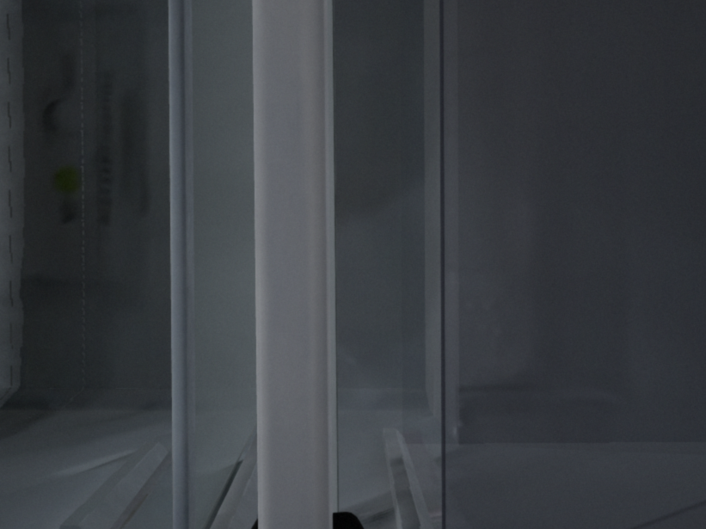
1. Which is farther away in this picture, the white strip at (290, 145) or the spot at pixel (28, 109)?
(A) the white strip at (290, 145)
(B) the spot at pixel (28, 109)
B
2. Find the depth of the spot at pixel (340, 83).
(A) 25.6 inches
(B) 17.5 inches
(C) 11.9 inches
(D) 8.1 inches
A
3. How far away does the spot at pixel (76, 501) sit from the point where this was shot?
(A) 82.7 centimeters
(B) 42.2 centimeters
B
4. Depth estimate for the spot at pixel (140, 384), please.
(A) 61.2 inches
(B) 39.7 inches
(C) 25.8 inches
C
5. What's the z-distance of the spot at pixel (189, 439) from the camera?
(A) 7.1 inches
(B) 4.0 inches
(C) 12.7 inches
C
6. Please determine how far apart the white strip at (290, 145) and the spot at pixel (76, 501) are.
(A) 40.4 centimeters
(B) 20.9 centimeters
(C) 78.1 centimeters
A
